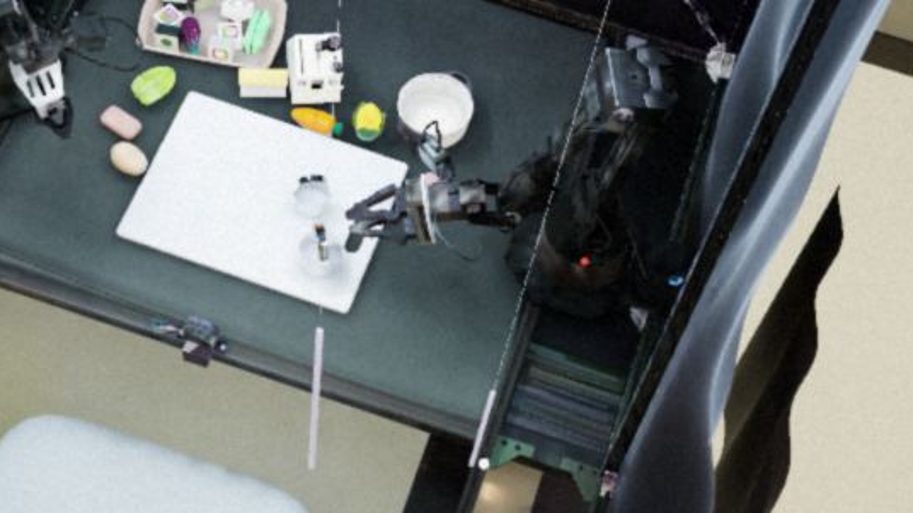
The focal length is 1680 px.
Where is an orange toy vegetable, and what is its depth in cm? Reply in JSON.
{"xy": [302, 118], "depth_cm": 255.6}
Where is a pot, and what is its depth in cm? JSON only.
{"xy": [430, 91], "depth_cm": 262.0}
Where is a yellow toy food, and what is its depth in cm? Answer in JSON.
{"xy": [373, 125], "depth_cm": 253.0}
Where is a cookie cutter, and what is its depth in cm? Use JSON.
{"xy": [315, 234], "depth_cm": 243.5}
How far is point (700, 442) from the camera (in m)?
1.903
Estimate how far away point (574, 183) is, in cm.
254.9
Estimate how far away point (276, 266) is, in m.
2.433
